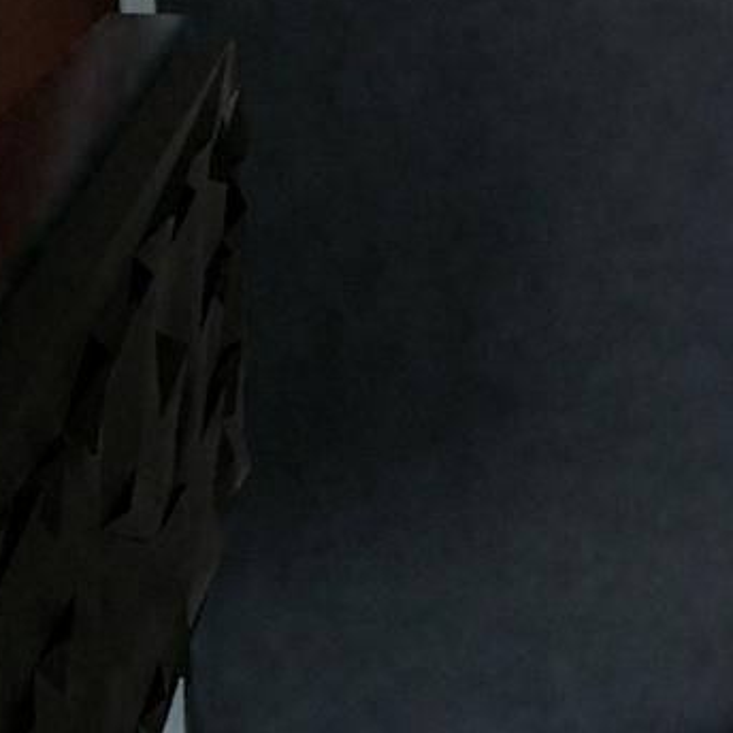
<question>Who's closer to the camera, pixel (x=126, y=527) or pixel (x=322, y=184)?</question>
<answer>Pixel (x=126, y=527).</answer>
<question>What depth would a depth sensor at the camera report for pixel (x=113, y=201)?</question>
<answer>About 6.6 cm.</answer>
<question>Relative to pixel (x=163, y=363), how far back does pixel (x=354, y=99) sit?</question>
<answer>About 7.7 cm.</answer>
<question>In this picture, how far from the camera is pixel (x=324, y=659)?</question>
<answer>About 16.8 cm.</answer>
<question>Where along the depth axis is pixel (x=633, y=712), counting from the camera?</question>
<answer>About 17.5 cm.</answer>
